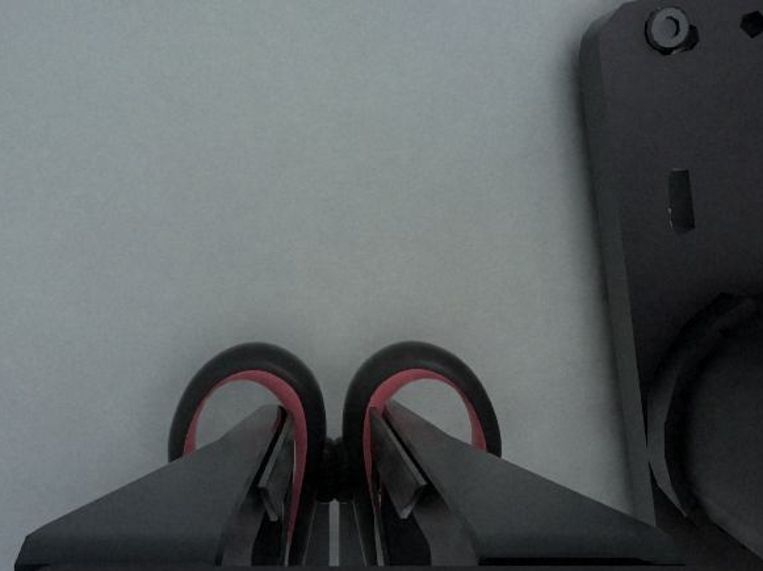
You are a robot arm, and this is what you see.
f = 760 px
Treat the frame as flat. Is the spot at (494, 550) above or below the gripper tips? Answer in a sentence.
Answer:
The spot at (494, 550) appears below the gripper tips in the frame.
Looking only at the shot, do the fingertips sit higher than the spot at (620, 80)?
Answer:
No.
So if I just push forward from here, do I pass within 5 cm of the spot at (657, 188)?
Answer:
no
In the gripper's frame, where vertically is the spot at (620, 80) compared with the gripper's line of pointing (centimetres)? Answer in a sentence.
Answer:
Go 6.5 cm up.
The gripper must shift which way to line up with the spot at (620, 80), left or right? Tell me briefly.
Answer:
Confirmed: right.
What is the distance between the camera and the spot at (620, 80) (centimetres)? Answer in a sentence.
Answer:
It's 16.6 cm away.
